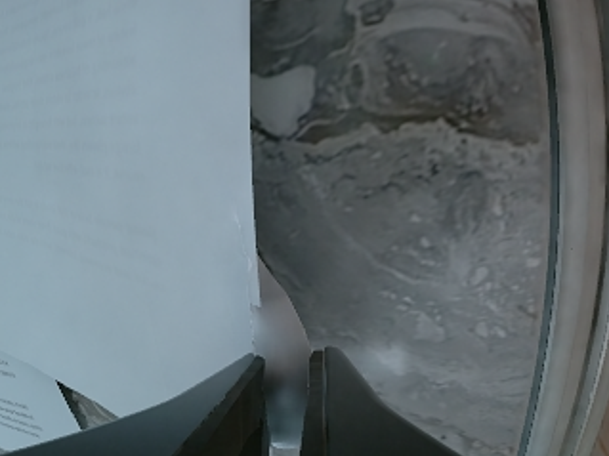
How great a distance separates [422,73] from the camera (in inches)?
3.63

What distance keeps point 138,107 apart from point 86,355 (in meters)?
0.090

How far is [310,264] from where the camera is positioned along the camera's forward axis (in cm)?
11.2

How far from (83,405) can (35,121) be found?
0.405 ft

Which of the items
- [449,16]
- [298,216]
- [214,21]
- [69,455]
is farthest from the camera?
[298,216]

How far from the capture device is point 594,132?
121 millimetres

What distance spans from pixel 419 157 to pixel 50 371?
15.7 cm

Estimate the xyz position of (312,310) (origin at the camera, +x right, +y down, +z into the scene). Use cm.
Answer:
(0.2, 2.3, 11.6)

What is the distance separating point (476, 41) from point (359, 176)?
4.5 cm

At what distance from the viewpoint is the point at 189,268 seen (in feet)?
0.282

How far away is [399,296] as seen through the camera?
0.358 ft

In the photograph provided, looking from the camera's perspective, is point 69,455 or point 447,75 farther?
point 447,75

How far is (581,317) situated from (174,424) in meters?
0.161

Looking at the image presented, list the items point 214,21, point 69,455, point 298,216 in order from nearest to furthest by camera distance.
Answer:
point 69,455, point 214,21, point 298,216

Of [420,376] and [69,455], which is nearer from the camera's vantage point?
[69,455]

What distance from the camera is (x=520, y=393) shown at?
4.32 inches

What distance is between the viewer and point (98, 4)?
0.080m

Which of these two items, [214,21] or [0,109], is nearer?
[214,21]

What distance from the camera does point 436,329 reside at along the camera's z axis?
0.359 ft

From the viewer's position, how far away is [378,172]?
0.333 feet

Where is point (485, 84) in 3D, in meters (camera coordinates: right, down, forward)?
(0.044, -0.034, 0.090)

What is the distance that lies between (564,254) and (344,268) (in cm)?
6.8

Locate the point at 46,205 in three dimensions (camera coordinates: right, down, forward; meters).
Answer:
(-0.080, -0.006, 0.111)
